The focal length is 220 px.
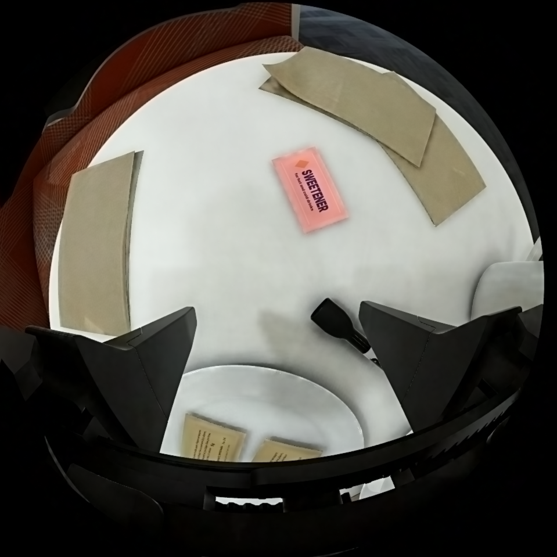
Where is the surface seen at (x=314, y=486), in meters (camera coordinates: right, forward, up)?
(0.006, 0.025, -0.033)

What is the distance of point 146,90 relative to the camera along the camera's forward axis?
42.6 centimetres

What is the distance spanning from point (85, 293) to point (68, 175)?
24.97 inches

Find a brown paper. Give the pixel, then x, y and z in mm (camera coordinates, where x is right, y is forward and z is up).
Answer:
(104, 189), at (-163, 153, 82)

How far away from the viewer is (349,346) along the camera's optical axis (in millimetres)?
151

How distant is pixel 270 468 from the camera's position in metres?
0.025

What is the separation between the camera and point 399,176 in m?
0.153

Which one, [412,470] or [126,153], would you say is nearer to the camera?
[412,470]

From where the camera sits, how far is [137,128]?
0.156m

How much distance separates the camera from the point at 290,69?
148mm

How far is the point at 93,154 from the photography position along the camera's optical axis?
0.419m

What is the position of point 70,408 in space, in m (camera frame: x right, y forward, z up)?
(-0.053, 0.032, -0.034)

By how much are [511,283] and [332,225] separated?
158mm

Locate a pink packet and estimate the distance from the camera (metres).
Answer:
(296, 169), 0.150 metres

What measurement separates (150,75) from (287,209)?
777mm

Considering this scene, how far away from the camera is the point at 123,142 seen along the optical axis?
15.6cm

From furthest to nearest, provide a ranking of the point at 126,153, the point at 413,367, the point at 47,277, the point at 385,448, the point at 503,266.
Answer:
the point at 47,277 → the point at 126,153 → the point at 503,266 → the point at 413,367 → the point at 385,448

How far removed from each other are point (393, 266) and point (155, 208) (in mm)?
190

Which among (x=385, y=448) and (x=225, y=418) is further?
(x=225, y=418)
